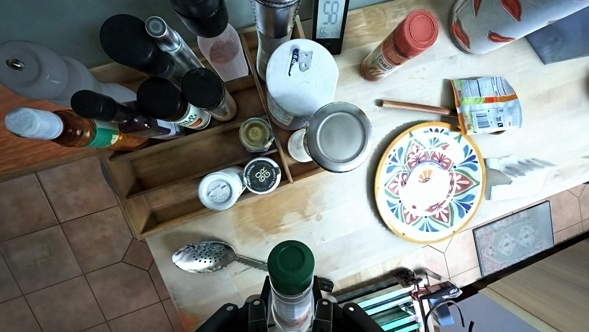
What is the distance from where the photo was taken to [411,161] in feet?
1.254

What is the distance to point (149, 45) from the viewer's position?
185 mm

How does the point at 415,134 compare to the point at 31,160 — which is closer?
the point at 415,134

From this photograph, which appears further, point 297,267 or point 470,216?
point 470,216

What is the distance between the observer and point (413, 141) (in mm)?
370

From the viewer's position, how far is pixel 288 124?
10.94 inches

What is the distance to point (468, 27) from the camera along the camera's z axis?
0.344 meters

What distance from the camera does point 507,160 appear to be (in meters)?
0.412

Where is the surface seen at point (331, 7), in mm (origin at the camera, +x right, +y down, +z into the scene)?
(60, -258, 287)

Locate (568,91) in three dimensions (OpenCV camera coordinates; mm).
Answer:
(664, -179, 427)

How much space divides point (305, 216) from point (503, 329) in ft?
6.125

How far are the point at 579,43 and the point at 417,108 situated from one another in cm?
34.5

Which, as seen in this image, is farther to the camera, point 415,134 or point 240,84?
point 415,134

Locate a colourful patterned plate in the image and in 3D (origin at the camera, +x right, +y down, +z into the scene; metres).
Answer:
[422,196], at (0.285, 0.067, 0.392)

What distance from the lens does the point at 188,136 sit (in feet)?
0.932

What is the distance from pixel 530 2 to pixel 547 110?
312 mm

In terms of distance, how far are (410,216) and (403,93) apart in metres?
0.268

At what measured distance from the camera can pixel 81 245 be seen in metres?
1.148
